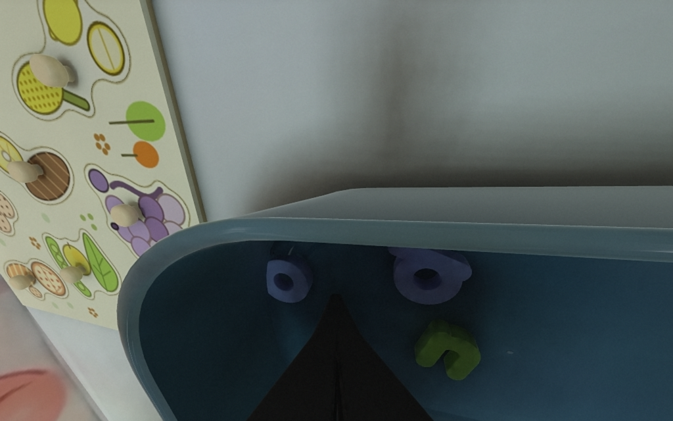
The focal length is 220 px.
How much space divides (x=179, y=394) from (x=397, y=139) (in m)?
0.114

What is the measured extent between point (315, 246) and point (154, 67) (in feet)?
0.313

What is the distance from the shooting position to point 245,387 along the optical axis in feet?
0.332

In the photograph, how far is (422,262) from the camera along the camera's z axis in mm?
84

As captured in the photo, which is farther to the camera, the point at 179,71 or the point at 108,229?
the point at 108,229

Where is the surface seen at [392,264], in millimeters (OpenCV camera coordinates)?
(24, 23, 96)

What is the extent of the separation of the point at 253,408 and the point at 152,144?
0.432 feet

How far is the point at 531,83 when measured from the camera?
2.59 inches

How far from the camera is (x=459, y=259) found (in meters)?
0.082

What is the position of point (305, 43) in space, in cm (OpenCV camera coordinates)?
(-1.0, -5.7, 7.6)

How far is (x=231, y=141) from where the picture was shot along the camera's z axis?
0.096m

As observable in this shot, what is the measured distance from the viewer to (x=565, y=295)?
8.3cm

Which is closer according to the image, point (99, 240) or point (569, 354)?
point (569, 354)

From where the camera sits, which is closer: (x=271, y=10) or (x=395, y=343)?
(x=271, y=10)

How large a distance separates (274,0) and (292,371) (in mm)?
110

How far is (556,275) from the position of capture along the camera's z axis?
0.081 metres

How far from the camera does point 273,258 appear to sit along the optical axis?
10.3 centimetres
